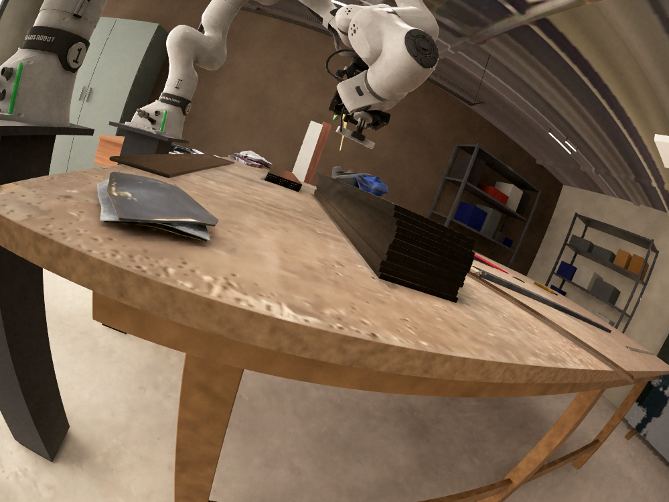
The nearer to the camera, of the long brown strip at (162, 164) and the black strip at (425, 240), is the black strip.
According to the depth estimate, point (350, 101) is 49.9 cm from the camera.
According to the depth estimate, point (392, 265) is 24.5 cm from the camera.
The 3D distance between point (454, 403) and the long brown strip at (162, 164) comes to 172.0 cm.
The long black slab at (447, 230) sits 24.1 cm from the camera.
